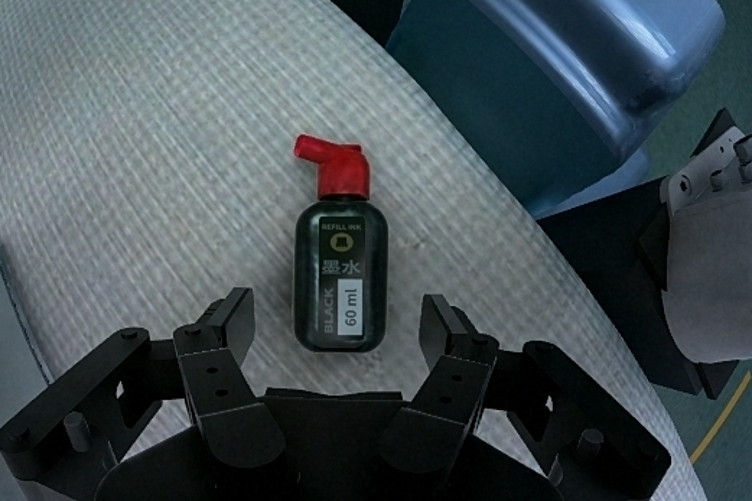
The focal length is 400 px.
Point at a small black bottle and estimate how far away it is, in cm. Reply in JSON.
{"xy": [322, 319], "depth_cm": 18.9}
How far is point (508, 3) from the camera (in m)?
0.29
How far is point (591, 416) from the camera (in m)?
0.07
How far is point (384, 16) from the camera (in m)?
0.47
